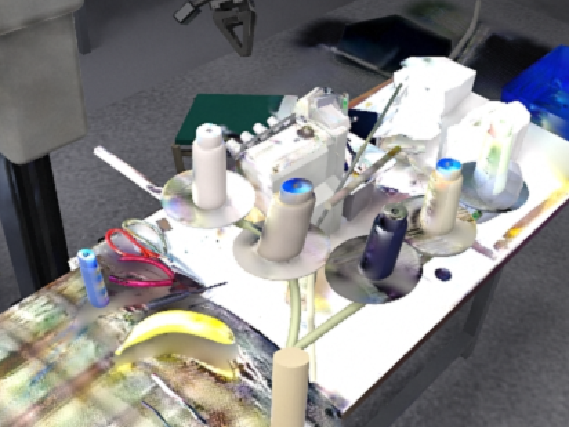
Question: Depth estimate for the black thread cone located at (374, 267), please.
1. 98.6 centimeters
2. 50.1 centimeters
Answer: 1

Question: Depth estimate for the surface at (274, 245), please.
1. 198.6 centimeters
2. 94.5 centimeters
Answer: 2

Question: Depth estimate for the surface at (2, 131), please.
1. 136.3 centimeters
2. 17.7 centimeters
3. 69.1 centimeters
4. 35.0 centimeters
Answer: 1

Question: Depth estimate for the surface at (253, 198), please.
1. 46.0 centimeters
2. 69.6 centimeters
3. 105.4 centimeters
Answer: 3

